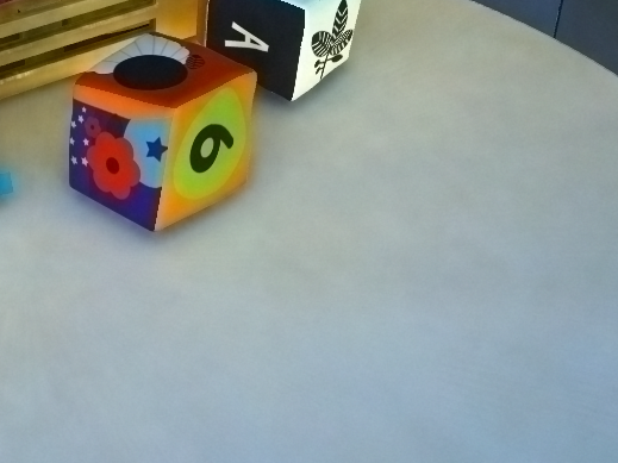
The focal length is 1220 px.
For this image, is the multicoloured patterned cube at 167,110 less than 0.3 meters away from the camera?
No

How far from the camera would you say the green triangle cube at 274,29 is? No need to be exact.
0.79 meters

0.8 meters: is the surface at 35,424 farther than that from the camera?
No

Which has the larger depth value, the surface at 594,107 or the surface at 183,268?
The surface at 594,107

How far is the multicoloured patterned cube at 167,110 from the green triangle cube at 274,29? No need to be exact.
0.16 meters

